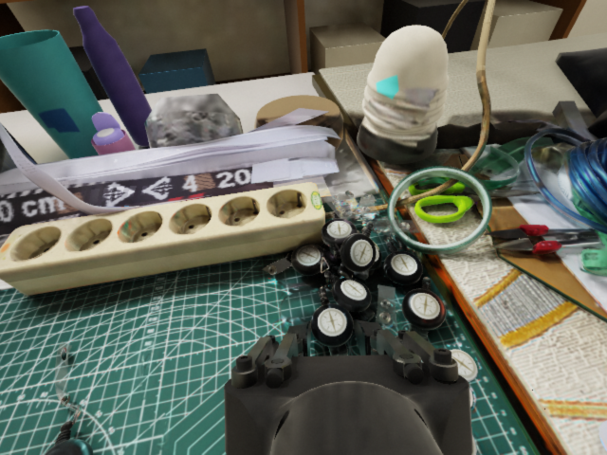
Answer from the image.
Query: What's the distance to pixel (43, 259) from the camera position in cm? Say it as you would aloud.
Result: twenty-four centimetres
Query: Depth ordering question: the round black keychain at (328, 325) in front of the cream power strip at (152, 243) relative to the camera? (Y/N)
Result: Y
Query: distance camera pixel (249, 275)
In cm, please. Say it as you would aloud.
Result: twenty-seven centimetres
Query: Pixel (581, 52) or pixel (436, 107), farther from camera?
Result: pixel (581, 52)
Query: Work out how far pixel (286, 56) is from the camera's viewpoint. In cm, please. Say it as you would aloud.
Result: one hundred twenty-nine centimetres
